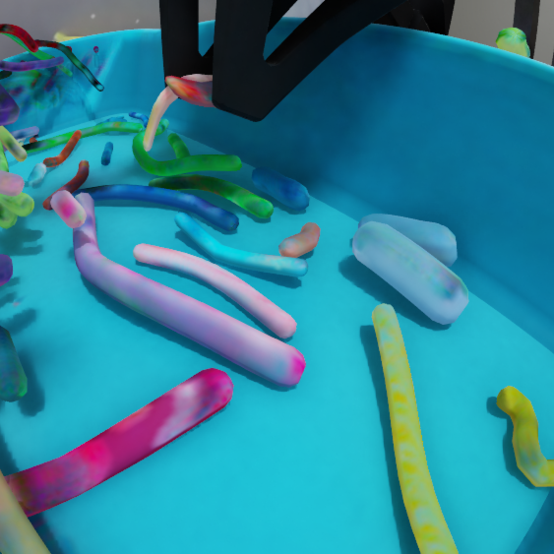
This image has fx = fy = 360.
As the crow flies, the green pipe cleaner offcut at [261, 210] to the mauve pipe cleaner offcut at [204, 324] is 5 cm.
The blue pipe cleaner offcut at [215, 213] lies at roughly 10 cm from the camera.
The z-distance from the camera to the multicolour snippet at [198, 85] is 9 cm.
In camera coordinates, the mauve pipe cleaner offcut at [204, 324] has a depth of 6 cm.
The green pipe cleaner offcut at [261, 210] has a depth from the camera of 10 cm.
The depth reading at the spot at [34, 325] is 7 cm.
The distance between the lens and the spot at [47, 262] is 9 cm.
